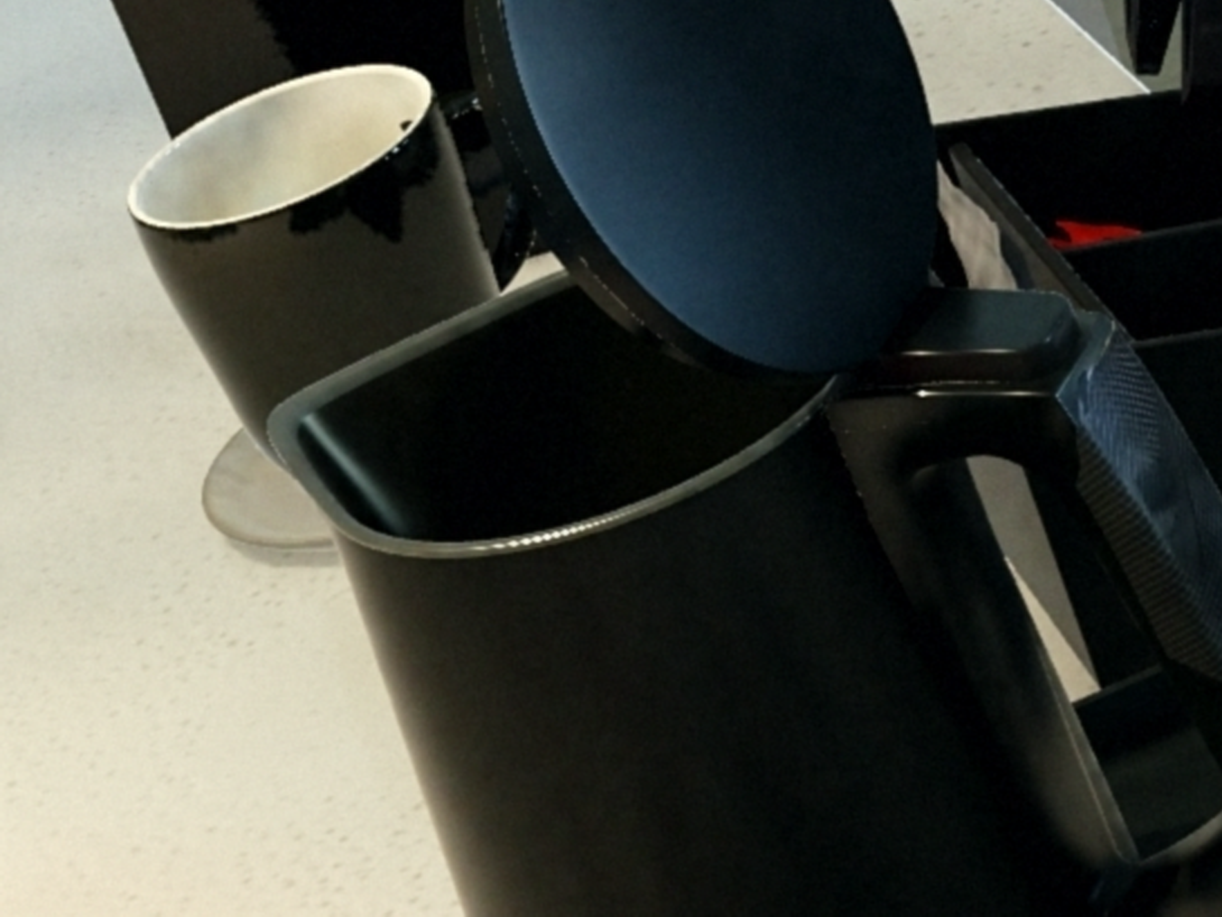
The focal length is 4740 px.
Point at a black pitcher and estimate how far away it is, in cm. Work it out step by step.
Location: (700, 465)
Edge pixels: (352, 587), (1065, 297)
Size in pixels = sqrt((1065 - 352)^2 + (587 - 297)^2) = 770 px
Physical size ≈ 14.4 cm
Depth = focal length * physical size / size in pixels = 4740 * 14.4 / 770 = 88.6 cm
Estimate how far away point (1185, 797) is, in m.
1.041
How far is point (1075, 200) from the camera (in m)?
1.222
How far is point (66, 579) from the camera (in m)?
1.331
